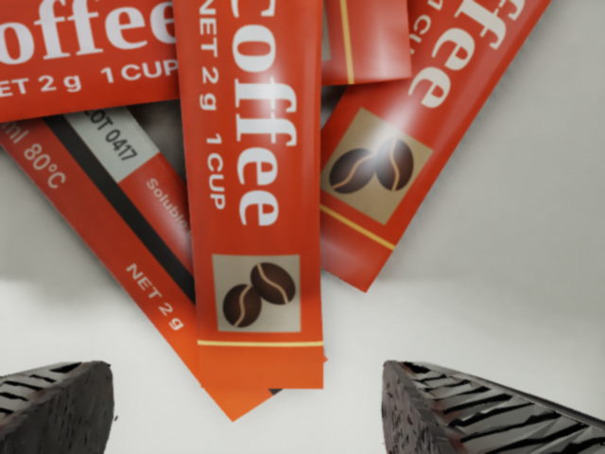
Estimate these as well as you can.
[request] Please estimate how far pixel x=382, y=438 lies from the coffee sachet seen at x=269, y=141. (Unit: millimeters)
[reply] 73 mm.
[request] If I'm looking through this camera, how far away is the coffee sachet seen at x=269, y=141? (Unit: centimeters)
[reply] 10.7 cm.
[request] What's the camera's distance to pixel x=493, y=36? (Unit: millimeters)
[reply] 112 mm.
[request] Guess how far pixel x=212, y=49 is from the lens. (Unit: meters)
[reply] 0.102 m.
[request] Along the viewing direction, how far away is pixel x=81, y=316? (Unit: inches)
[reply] 5.2 in.
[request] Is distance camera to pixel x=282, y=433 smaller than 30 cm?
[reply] Yes.
